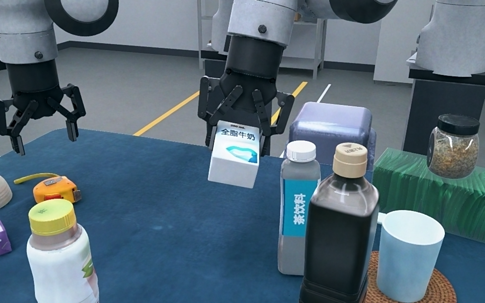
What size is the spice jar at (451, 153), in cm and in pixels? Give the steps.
True size ≈ 8.4 cm
Edges: (427, 150), (477, 158)
Apparent size = √((477 − 427)² + (158 − 150)²) = 51 px
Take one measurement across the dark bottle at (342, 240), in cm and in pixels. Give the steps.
True size ≈ 7.2 cm
Edges: (305, 236), (373, 244)
Apparent size = √((373 − 305)² + (244 − 236)²) = 68 px
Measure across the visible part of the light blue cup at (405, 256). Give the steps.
True size ≈ 7.5 cm
Edges: (378, 256), (437, 256)
Apparent size = 437 − 378 = 59 px
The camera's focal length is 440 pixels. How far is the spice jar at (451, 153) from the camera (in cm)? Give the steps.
Distance from the camera = focal length × true size / apparent size = 440 × 8.4 / 51 = 72.5 cm
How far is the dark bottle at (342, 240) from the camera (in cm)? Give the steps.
Distance from the camera = focal length × true size / apparent size = 440 × 7.2 / 68 = 46.6 cm
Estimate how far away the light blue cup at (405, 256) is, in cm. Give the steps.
Distance from the camera = focal length × true size / apparent size = 440 × 7.5 / 59 = 55.9 cm
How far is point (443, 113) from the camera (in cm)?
94.8
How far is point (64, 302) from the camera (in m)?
0.420
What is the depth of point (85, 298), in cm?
43.2
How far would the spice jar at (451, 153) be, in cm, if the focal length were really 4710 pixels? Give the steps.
Distance from the camera = focal length × true size / apparent size = 4710 × 8.4 / 51 = 775.8 cm
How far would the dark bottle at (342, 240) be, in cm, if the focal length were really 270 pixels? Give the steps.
Distance from the camera = focal length × true size / apparent size = 270 × 7.2 / 68 = 28.6 cm
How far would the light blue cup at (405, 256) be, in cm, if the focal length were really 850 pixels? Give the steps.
Distance from the camera = focal length × true size / apparent size = 850 × 7.5 / 59 = 108.1 cm
